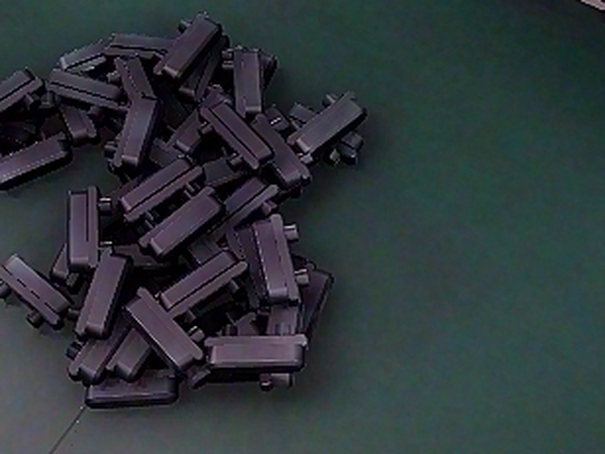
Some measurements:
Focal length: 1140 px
So how far away from us is the spot at pixel (266,350) in this picture? No need to be exact.
Approximately 0.15 meters.
For the log: distance between the spot at pixel (61,325) and the dark plastic component at (272,346)? No need to be exact.
The distance is about 0.03 meters.
Looking at this photo, what's the depth of the dark plastic component at (272,346)? No need to be exact.
Maybe 0.15 meters.
How far is the spot at pixel (61,325) from me, looking through this camera? No need to be exact.
It's about 0.16 meters away.
what is distance of the spot at pixel (272,207) to the camera
No need to be exact.
Its depth is about 0.16 meters.
Tell me the distance from the viewpoint to the spot at pixel (107,248). No need to be exact.
It's about 0.16 meters away.
What's the depth to the spot at pixel (63,73)? No need to be exact.
Around 0.18 meters.
